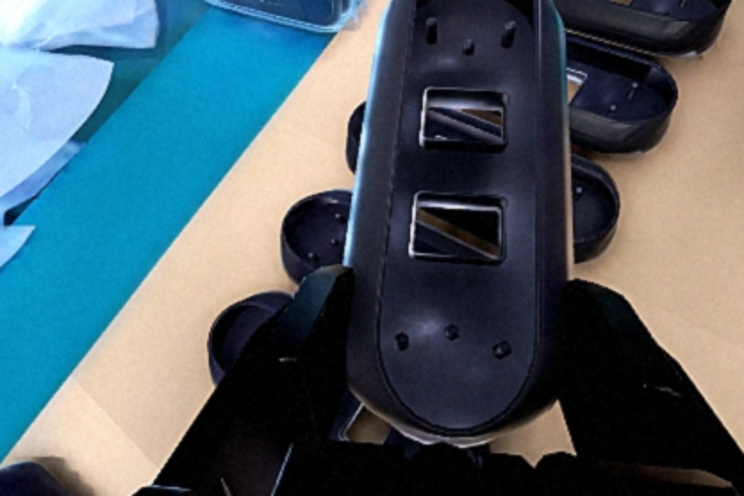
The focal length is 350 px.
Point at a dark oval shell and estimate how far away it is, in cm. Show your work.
Location: (630, 90)
Edge pixels: (596, 151), (626, 52)
Span in the image = sqrt((626 - 596)**2 + (151 - 52)**2) = 103 px
Actual span ~ 5.3 cm
Distance = focal length * actual span / span in the image = 350 * 5.3 / 103 = 18.0 cm
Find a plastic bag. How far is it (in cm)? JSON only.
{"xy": [11, 124], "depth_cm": 25.1}
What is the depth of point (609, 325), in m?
0.067
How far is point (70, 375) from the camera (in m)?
0.205
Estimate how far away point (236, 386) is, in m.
0.060
